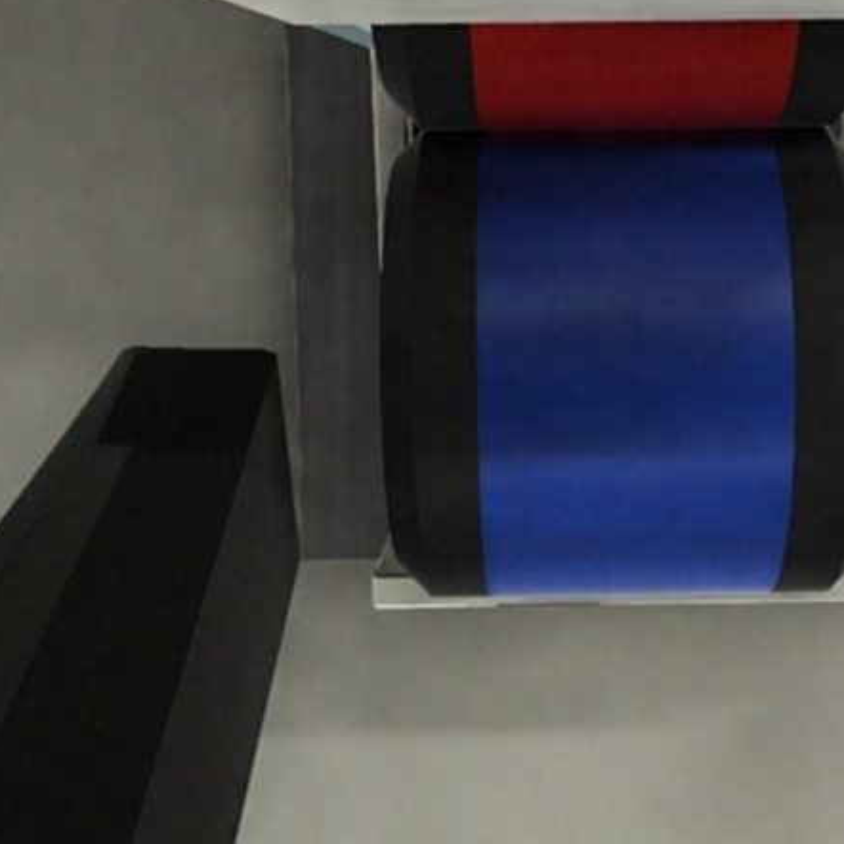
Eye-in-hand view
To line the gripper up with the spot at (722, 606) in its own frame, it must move 0.039m down.
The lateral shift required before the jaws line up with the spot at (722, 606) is 0.011m right.
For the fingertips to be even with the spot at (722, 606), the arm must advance 0.025m.
